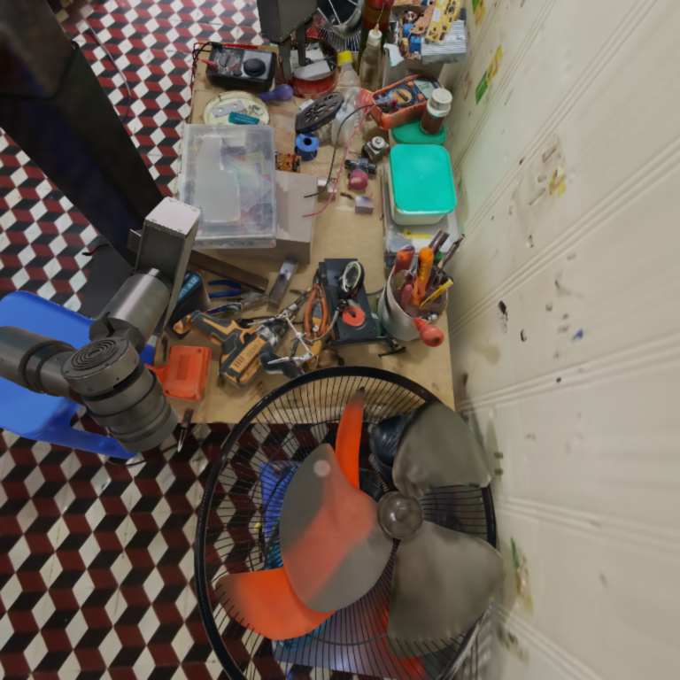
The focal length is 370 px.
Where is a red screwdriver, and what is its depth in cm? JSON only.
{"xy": [437, 336], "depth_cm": 54.7}
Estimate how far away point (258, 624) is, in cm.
49.9
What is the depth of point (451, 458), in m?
0.620
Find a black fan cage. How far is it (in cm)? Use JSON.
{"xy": [277, 393], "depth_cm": 56.9}
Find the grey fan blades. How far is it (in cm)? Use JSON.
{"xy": [453, 594], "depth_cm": 57.2}
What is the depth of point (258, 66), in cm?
86.2
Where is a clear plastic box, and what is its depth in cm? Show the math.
Pixel: (232, 183)
Endpoints: (227, 123), (227, 248)
Span in the image = 248 - 123 = 125 px
Physical span ≈ 24.3 cm
Depth = focal length · physical span / span in the image = 370 · 24.3 / 125 = 71.9 cm
